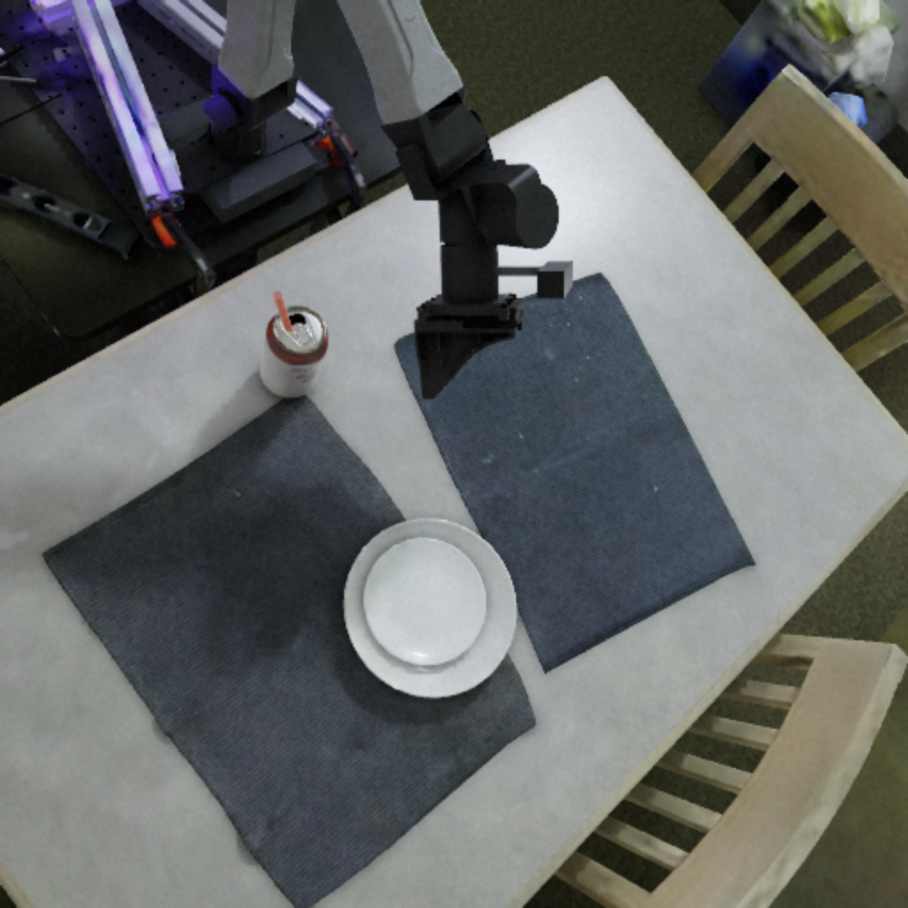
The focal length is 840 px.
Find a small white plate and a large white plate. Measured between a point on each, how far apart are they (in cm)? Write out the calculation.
Small white plate: at (405, 593), depth ~ 93.2 cm
Large white plate: at (485, 644), depth ~ 94.0 cm
Gap across the image ~ 10.6 cm
Depth gap = 94.0 - 93.2 = 0.8 cm
Total distance = sqrt(gap across the image**2 + depth gap**2) = sqrt(10.6**2 + 0.8**2) = 10.6 cm
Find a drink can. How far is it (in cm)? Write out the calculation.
Location: (282, 369)
Opposite edges: (264, 346), (324, 356)
Size in the image = sqrt((324 - 264)**2 + (356 - 346)**2) = 61 px
Real size ~ 6.3 cm
Distance = focal length * real size / size in the image = 840 * 6.3 / 61 = 86.8 cm
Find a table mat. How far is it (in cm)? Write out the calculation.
Location: (247, 664)
Opposite edges: (176, 472), (425, 817)
Size in the image = sqrt((425 - 176)**2 + (817 - 472)**2) = 425 px
Real size ~ 45.1 cm
Distance = focal length * real size / size in the image = 840 * 45.1 / 425 = 89.1 cm
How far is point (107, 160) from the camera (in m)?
1.013
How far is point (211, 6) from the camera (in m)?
1.122
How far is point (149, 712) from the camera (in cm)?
83.8
